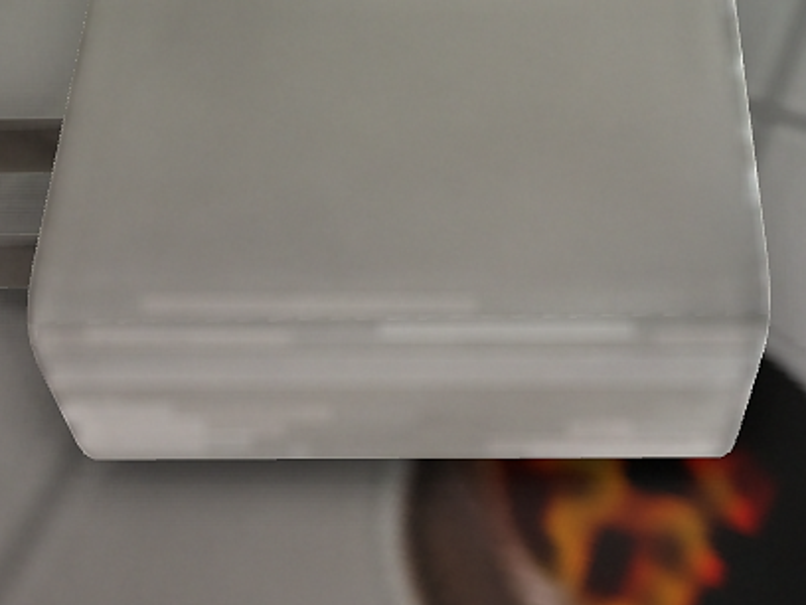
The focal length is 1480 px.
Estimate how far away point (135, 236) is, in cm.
11.6
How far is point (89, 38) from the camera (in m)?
0.127
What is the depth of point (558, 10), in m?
0.127
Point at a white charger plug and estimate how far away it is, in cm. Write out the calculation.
Location: (238, 291)
Opposite edges: (39, 229), (764, 229)
Apparent size = 764 - 39 = 725 px
True size ≈ 5.7 cm
Distance from the camera = focal length × true size / apparent size = 1480 × 5.7 / 725 = 11.6 cm
